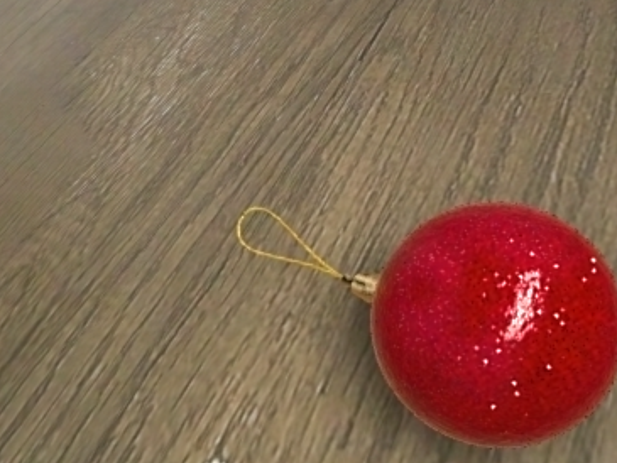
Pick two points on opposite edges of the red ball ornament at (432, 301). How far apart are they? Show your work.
Real span ≈ 3.6 cm
Edges: (430, 218), (436, 430)
Span in pixels = √((436 − 430)² + (430 − 218)²) = 212 px
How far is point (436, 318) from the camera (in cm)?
7.3
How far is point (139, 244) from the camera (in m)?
0.161
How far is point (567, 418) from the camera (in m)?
0.074
